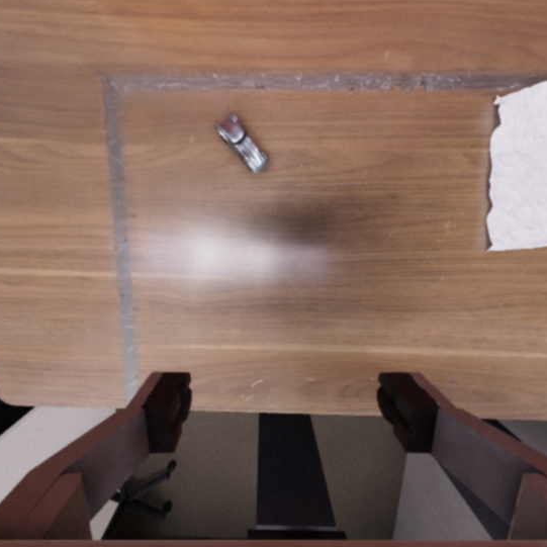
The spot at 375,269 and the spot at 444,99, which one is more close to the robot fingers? spot at 375,269
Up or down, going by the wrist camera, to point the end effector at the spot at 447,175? up
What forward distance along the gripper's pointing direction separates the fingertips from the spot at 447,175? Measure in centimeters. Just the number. 18.8
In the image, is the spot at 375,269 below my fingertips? no
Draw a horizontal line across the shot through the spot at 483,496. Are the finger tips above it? yes
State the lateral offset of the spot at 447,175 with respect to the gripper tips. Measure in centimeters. 22.9 to the right
